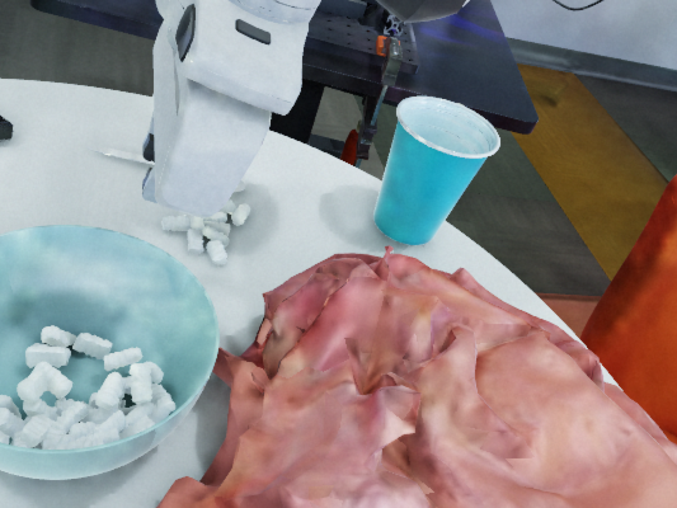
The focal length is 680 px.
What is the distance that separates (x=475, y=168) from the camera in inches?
23.25

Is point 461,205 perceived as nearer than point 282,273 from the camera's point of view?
No

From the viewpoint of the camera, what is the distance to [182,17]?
36.8 centimetres

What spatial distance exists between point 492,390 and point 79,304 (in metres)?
0.28

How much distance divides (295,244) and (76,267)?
201mm

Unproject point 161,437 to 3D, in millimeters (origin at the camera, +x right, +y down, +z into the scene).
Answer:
(-98, 102, 375)

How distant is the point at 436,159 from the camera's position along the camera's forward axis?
57.2cm

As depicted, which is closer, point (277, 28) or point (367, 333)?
point (277, 28)

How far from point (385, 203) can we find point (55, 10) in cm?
42.2

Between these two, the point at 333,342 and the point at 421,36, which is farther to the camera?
the point at 421,36

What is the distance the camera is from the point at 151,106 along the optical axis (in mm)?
700

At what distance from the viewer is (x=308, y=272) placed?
50.9cm

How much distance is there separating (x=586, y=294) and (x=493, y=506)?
172.2cm

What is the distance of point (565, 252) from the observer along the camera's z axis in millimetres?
2103

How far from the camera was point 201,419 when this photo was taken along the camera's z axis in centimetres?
44.6

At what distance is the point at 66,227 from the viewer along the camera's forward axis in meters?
0.44

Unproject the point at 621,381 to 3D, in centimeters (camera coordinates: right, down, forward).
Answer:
(41.4, 18.7, 101.2)
